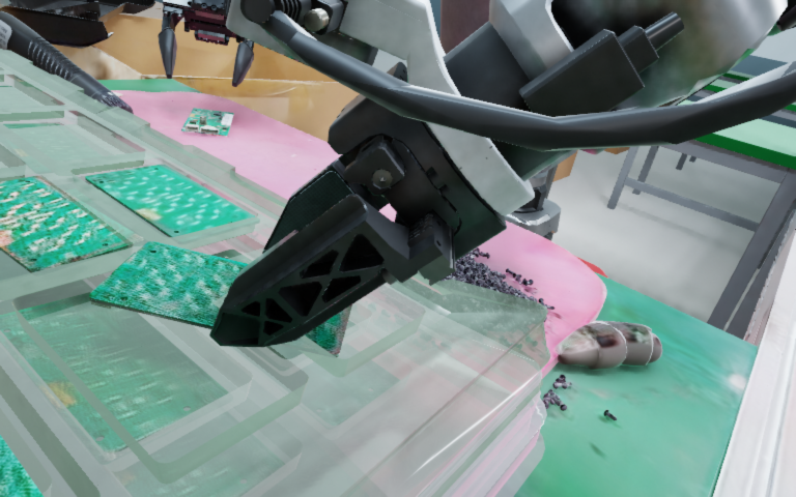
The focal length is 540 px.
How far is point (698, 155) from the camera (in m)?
1.33
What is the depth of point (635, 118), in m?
0.08
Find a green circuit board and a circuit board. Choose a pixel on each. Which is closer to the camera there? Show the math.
Green circuit board: at (177, 211), depth ≈ 27.9 cm
Circuit board: at (210, 118), depth ≈ 62.4 cm
Compare the depths: 27.9 < 62.4
Closer to the camera: green circuit board
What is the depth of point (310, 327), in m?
0.17
